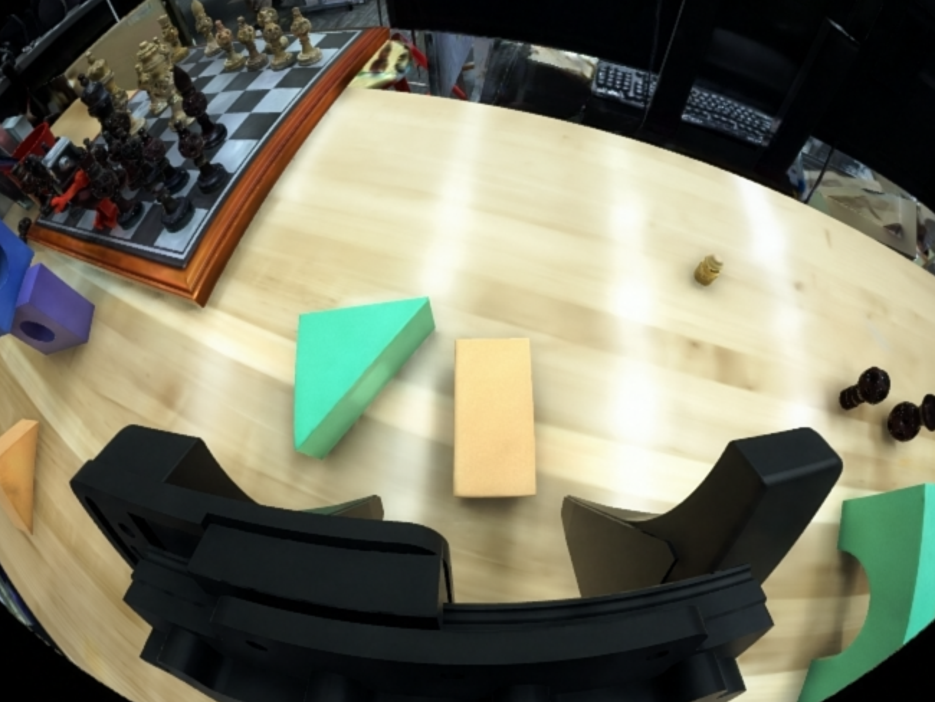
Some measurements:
Q: depth from camera for the purple block at (52, 321)
Use m.
A: The photo places the purple block at (52, 321) at a depth of 0.195 meters.
Q: End effector frame, image vertical: up or down toward the green triangle block at (347, 366)?
A: To face the green triangle block at (347, 366) head-on, the arm should shift in its camera frame up.
Q: Suppose you drive the end effector forward by 0.5 meters. Would you still come up short of the black bishop at (194, 97)? True or false?
A: False.
Q: Should the end effector go left or right so it's aligned with the purple block at (52, 321)?
A: Compared with the jaws, the purple block at (52, 321) is off to the left.
Q: TCP to the blue block at (17, 265), side/vertical/depth components (m)?
A: Your fingertips get to the blue block at (17, 265) if you move the hand 0.357 meters to the left, 0.094 meters up and 0.066 meters forward.
Q: lateral delta fingertips to the green triangle block at (347, 366)
Use m.
A: The lateral shift required before the jaws line up with the green triangle block at (347, 366) is 0.062 meters to the left.
Q: how much do we translate the arm in the plane normal to the approach direction to target the black bishop at (194, 97)
Use m.
A: For a straight-on approach to the black bishop at (194, 97), shift the end effector 0.238 meters to the left and 0.194 meters up.
